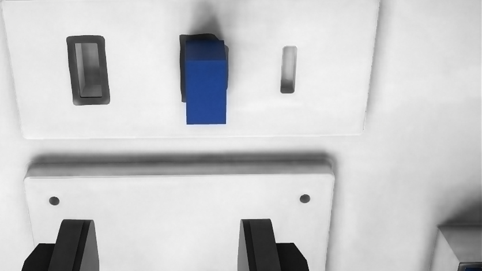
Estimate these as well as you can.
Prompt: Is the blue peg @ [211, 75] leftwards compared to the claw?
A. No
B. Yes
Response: A.

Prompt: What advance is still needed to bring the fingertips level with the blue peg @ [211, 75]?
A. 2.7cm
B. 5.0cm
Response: B.

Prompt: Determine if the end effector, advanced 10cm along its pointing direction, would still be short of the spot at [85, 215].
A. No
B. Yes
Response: A.

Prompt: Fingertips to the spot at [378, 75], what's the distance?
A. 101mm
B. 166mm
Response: A.

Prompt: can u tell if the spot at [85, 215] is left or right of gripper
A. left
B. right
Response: A.

